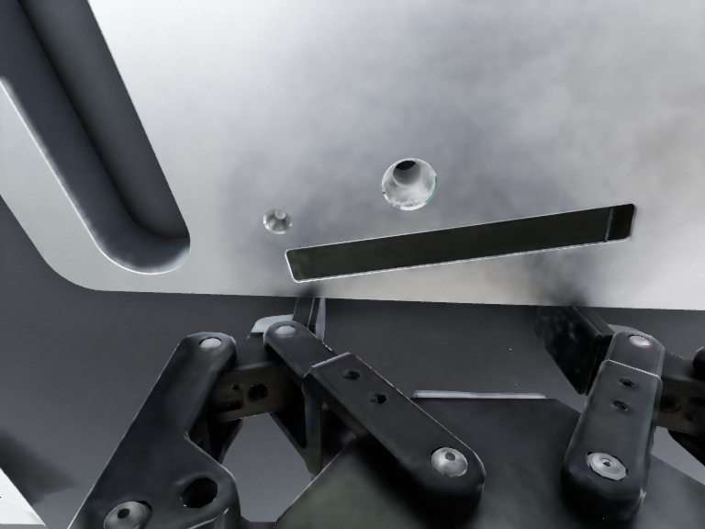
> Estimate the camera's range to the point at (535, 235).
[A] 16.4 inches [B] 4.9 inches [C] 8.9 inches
B
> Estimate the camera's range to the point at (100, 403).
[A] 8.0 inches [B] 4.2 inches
A
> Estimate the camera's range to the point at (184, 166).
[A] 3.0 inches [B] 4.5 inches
B
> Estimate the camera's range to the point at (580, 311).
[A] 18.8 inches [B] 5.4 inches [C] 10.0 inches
B
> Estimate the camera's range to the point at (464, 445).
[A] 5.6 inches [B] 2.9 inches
B
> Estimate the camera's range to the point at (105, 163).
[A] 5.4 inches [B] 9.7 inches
A
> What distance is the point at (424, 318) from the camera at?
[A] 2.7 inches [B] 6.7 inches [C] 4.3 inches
B
